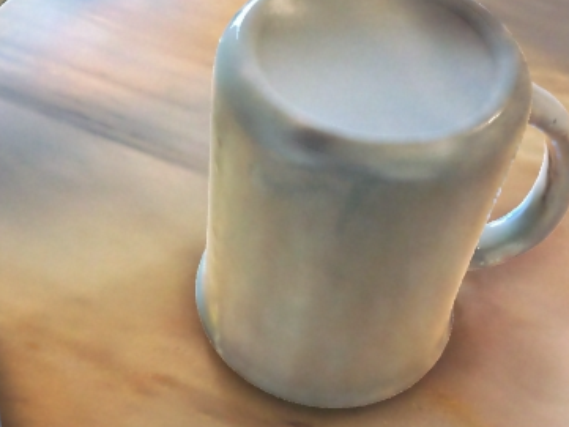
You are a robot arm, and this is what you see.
Input: Nearer to camera: the surface at (x=364, y=183), or the surface at (x=456, y=270)?
Output: The surface at (x=364, y=183).
Input: Nearer to camera: the surface at (x=431, y=426), or the mug located at (x=399, y=134)?
Output: The mug located at (x=399, y=134).
Input: Nearer to camera: the surface at (x=355, y=73), or the surface at (x=35, y=3)?
Output: The surface at (x=355, y=73).
Input: Nearer to camera: the surface at (x=82, y=76), or the surface at (x=369, y=352)?
Output: The surface at (x=369, y=352).
Input: How far is the mug located at (x=399, y=134) from the surface at (x=35, y=3)?
Output: 22.8 cm.
Input: How far are the surface at (x=355, y=73) and the surface at (x=364, y=183) from each other?
Output: 2.8 cm.
Input: Please give distance of the surface at (x=82, y=76) from the surface at (x=456, y=270).
Output: 17.8 cm.
